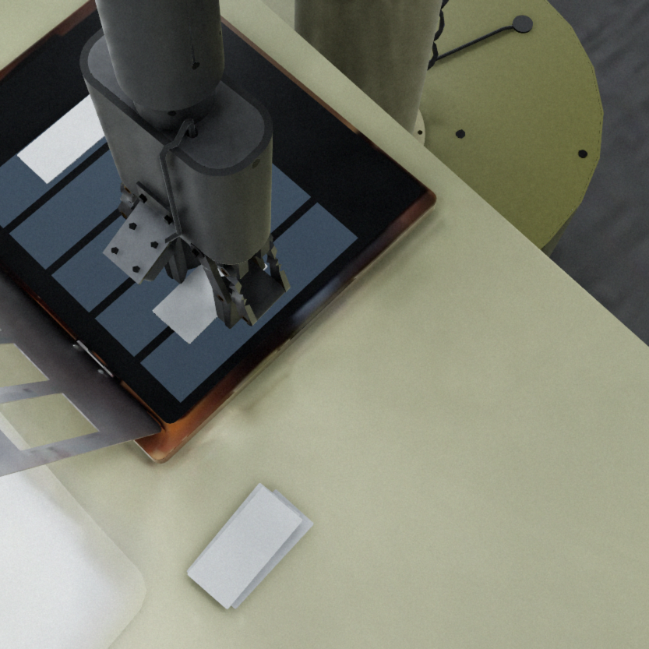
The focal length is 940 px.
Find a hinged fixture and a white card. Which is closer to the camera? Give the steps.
Hinged fixture: at (337, 164), depth ~ 68.2 cm
White card: at (237, 558), depth ~ 60.3 cm
Depths: 60.3 < 68.2
Closer to the camera: white card
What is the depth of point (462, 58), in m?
1.294
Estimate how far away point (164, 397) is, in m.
0.632
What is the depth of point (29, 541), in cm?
61.1
